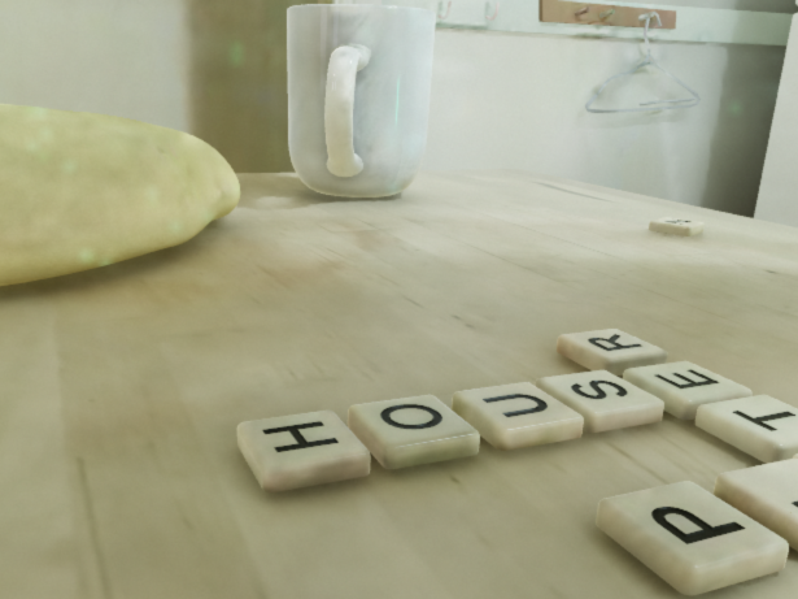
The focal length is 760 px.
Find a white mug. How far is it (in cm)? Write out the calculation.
Position in the image: (349, 127)
Endpoints: (361, 4), (361, 197)
Size in pixels = 197 − 4 = 193 px
Physical size ≈ 9.7 cm
Depth = focal length × physical size / size in pixels = 760 × 9.7 / 193 = 38.2 cm
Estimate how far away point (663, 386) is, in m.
0.160
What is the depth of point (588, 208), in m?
0.415
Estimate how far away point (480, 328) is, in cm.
21.1
